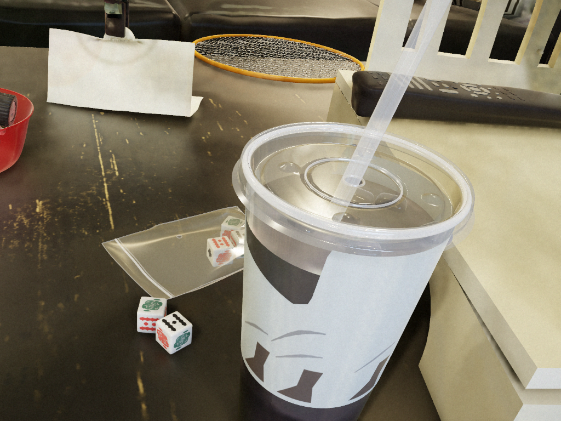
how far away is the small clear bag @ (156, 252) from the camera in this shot 37.4 cm
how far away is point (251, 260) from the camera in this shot 20.1 cm
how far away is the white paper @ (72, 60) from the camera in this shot 59.7 cm
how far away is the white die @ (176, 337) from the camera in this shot 30.7 cm
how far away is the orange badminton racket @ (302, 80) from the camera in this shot 78.0 cm
